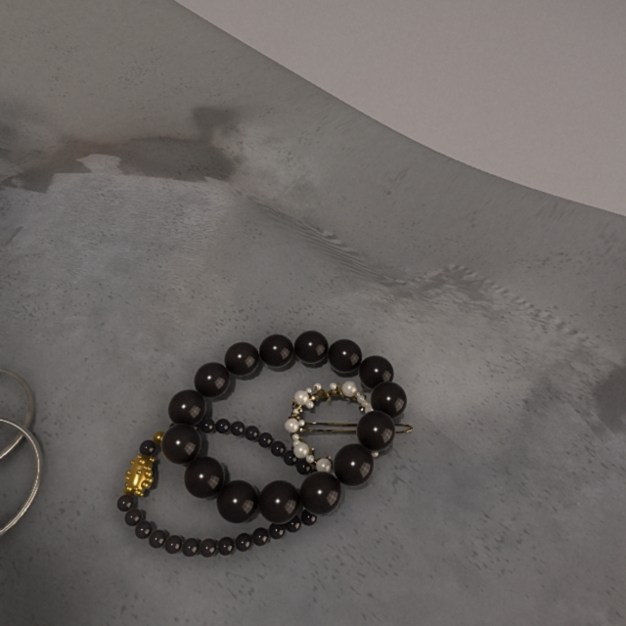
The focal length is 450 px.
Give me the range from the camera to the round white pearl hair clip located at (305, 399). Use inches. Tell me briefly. Around 7.4 in.
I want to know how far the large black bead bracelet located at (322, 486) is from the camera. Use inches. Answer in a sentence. I'd estimate 6.4 in.
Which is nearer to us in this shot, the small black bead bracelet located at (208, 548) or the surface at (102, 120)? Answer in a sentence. The small black bead bracelet located at (208, 548) is in front.
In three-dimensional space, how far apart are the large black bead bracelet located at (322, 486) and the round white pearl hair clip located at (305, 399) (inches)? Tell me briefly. Somewhere around 1.5 in.
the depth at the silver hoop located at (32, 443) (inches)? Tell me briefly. Roughly 7.2 in from the viewpoint.
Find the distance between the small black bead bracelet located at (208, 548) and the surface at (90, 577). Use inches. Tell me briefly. About 1.7 in apart.
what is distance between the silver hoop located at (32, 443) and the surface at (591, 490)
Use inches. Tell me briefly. Roughly 8.9 in in a straight line.
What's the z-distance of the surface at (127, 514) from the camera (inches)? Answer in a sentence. The depth is 6.6 in.
